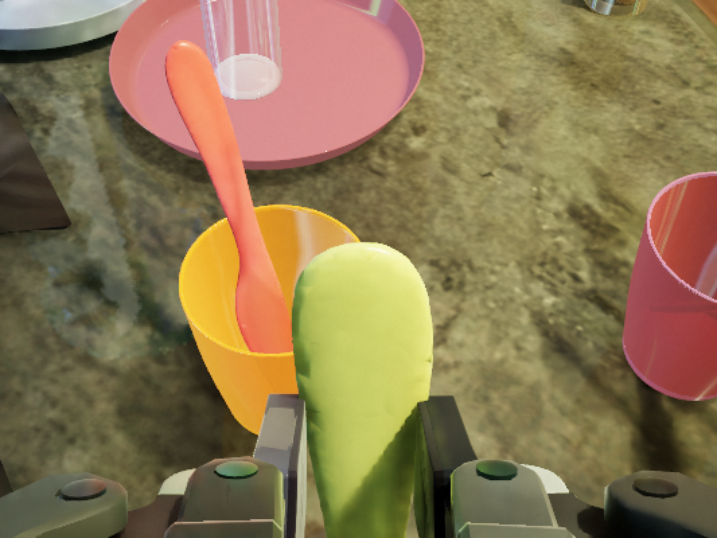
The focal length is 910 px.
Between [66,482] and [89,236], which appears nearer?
[66,482]

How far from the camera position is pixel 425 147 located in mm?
521

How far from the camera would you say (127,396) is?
416 millimetres

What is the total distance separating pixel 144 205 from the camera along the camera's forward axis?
1.607 ft

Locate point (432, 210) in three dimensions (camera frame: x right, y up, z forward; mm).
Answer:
(40, 32, 490)

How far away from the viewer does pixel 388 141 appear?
52.3 centimetres

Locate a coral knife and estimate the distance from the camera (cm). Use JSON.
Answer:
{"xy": [207, 137], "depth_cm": 35.6}

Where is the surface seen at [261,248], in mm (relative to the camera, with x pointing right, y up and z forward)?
(-40, 9, 376)

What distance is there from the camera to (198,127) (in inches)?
13.95

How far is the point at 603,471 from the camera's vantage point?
39.6 cm

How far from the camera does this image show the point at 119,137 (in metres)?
0.522

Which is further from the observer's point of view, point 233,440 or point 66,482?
point 233,440

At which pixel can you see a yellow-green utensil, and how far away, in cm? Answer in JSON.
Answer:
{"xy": [366, 385], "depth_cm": 15.4}

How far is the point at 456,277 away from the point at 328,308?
321 millimetres

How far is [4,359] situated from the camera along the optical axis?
0.427 meters

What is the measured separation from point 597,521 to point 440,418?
3.6cm

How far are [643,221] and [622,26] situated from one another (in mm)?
171

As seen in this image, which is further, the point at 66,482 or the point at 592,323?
the point at 592,323

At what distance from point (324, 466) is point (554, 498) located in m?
0.052
